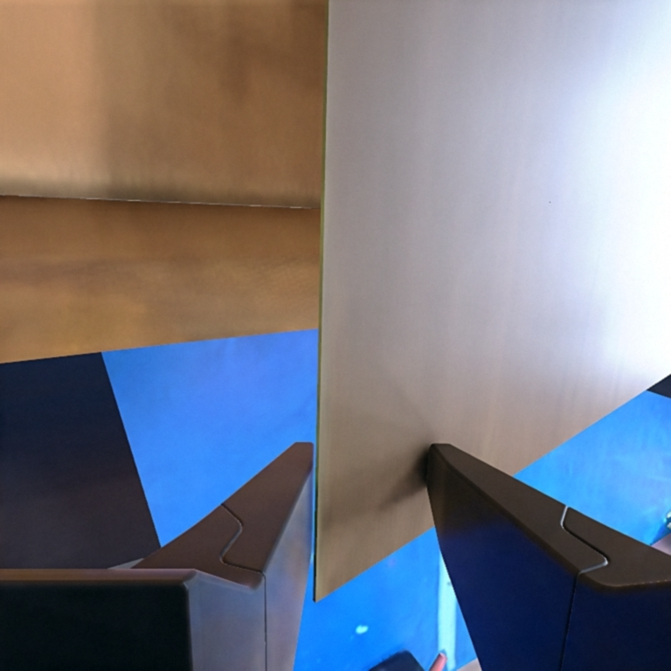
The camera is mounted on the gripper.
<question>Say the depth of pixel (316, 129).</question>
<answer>~153 millimeters</answer>
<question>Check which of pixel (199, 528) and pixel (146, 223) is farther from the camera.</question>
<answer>pixel (146, 223)</answer>
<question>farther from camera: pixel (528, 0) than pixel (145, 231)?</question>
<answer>no</answer>
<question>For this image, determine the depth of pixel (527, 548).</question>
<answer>~64 millimeters</answer>
